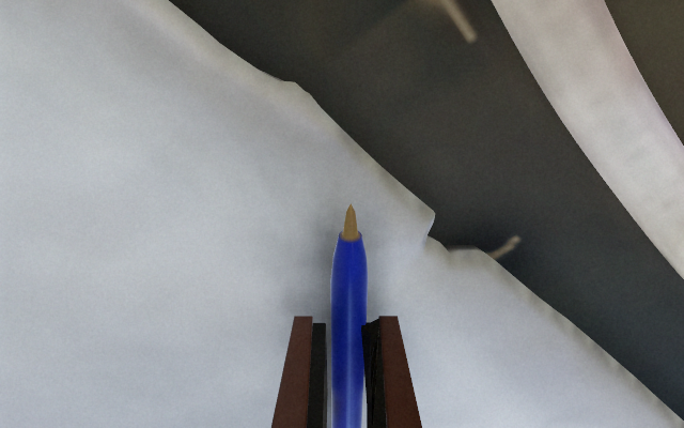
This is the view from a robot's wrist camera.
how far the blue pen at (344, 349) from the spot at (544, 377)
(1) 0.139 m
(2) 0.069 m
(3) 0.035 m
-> (2) 0.069 m
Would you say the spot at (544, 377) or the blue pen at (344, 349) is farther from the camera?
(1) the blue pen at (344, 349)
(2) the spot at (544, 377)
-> (2) the spot at (544, 377)
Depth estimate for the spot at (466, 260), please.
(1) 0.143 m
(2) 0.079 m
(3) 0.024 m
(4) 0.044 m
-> (1) 0.143 m
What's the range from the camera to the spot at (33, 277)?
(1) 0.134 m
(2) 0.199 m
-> (1) 0.134 m
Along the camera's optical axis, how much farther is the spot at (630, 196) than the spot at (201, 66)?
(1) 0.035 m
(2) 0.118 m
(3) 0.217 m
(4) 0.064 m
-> (1) 0.035 m
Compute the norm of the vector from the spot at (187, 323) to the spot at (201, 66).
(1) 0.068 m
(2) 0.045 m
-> (1) 0.068 m
